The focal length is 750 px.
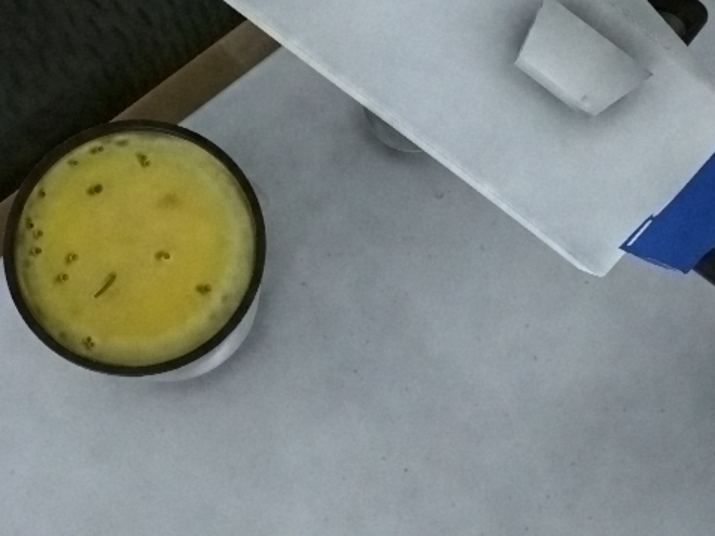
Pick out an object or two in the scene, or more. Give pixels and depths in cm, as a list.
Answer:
- dark candle jar [140, 286]: 24.9 cm

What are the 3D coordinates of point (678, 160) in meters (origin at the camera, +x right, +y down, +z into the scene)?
(0.056, -0.019, 0.143)

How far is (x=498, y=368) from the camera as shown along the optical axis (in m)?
0.358

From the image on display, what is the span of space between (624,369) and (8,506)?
0.940ft

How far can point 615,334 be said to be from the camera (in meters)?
0.369

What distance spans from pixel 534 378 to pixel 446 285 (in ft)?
0.190

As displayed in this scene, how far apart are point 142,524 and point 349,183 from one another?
18.4 cm

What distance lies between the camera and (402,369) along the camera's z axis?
0.352 m

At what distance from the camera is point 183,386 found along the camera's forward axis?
1.105ft

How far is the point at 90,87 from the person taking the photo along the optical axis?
0.428 meters

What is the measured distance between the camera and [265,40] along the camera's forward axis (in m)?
0.419

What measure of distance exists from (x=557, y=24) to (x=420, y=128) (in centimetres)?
2.9

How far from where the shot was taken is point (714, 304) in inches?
14.87

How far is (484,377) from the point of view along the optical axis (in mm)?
356

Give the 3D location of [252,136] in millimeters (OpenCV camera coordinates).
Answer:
(-53, -65, 364)
